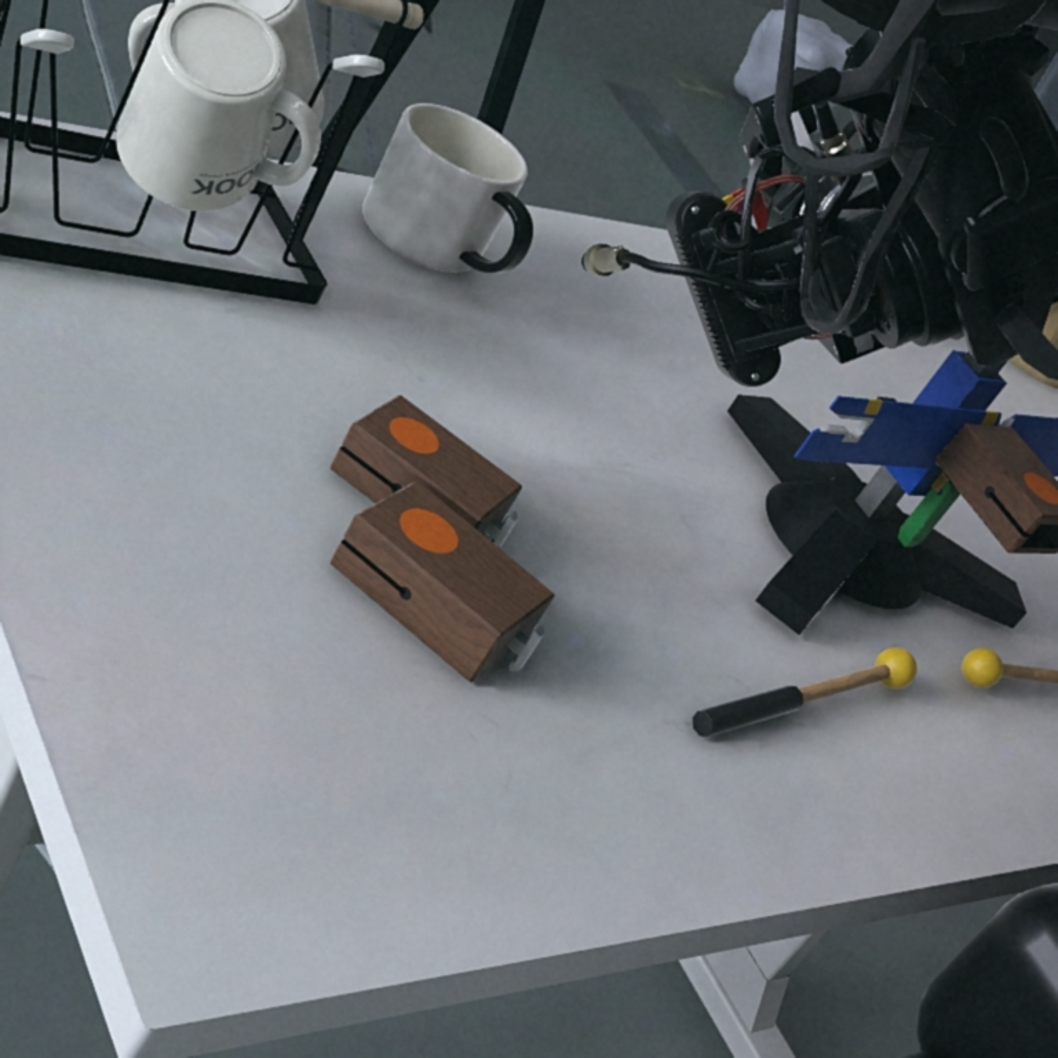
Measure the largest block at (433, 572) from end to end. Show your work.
True size ≈ 10.6 cm
Endpoints: (360, 512), (531, 654)
Size in the image = √((531 − 360)² + (654 − 512)²) = 222 px
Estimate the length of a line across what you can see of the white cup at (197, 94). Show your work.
True size ≈ 10.7 cm
Endpoints: (162, 18), (245, 196)
Size in the image = √((245 − 162)² + (196 − 18)²) = 196 px
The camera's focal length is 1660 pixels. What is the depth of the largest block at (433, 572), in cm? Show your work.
Depth = focal length × true size / size in the image = 1660 × 10.6 / 222 = 79.3 cm
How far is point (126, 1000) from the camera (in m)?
0.585
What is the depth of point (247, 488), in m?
0.823
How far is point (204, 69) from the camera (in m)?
0.818
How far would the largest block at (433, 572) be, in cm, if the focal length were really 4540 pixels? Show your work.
Depth = focal length × true size / size in the image = 4540 × 10.6 / 222 = 216.8 cm
